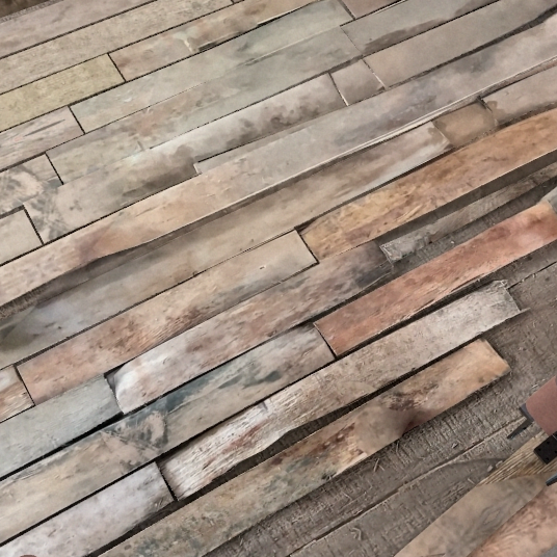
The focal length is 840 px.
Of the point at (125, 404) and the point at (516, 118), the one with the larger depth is the point at (516, 118).
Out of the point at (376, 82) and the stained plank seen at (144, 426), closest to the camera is the stained plank seen at (144, 426).
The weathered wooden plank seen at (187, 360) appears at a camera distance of 4 feet.
